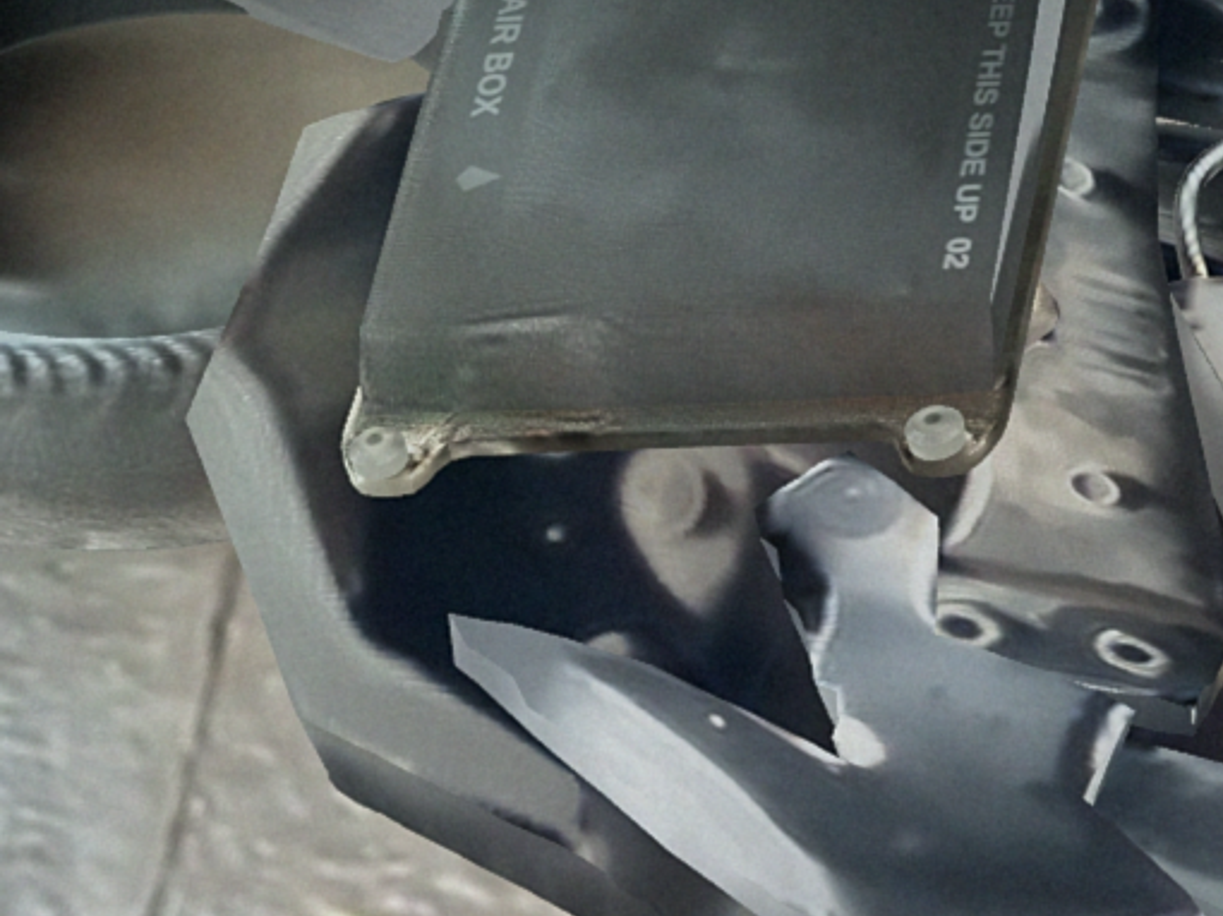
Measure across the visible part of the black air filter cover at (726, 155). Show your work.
Actual size ≈ 12.1 cm
Edges: (407, 155), (1064, 155)
Size in pixels = 1064 - 407 = 657 px
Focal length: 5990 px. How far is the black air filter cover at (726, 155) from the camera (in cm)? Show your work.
Distance from the camera = focal length · actual size / size in pixels = 5990 · 12.1 / 657 = 110.3 cm
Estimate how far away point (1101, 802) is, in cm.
102.4
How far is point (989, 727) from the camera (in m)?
1.015
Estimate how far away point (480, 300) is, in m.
1.076
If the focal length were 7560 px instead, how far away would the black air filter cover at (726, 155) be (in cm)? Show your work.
Distance from the camera = focal length · actual size / size in pixels = 7560 · 12.1 / 657 = 139.2 cm
